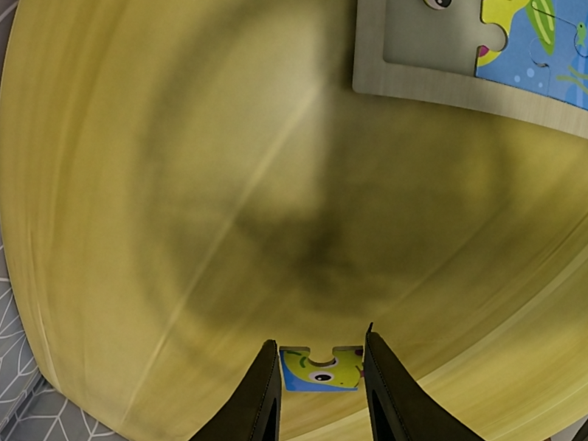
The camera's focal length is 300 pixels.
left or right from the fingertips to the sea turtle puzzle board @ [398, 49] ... right
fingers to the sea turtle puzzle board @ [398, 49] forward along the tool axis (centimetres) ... 2.9
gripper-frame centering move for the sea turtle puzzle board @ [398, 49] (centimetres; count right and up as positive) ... (2.4, 9.3)
